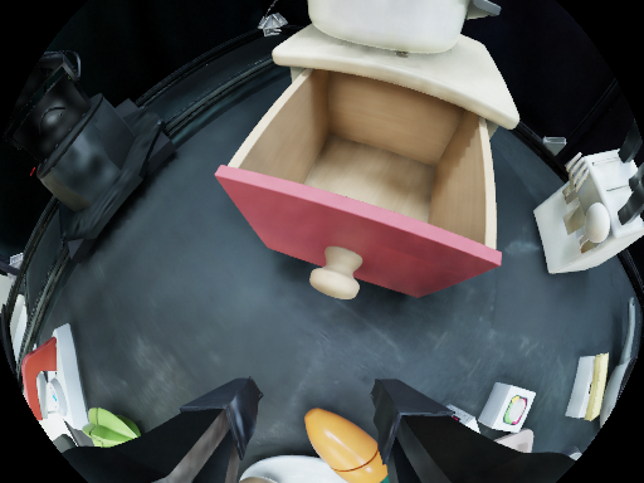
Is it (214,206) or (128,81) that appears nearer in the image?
(214,206)

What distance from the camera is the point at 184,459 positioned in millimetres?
27

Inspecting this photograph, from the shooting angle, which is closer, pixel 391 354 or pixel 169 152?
pixel 391 354

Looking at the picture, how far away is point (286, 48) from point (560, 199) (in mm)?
262

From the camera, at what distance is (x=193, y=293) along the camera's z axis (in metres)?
0.17

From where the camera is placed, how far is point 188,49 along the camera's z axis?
27.3 centimetres

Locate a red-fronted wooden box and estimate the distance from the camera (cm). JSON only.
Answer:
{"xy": [388, 214], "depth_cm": 7.3}

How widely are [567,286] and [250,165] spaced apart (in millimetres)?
323

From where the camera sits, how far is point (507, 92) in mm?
90

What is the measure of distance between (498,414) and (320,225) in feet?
0.62

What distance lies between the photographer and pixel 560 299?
5.77 inches

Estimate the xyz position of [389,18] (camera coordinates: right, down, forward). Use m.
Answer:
(0.034, -0.112, 0.074)

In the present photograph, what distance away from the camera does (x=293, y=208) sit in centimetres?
8.6

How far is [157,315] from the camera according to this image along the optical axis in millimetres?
158

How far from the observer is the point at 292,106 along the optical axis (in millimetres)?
109

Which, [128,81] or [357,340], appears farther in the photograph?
[128,81]

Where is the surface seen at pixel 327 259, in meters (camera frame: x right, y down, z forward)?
(0.003, 0.009, 0.111)

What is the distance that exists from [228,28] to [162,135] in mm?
317
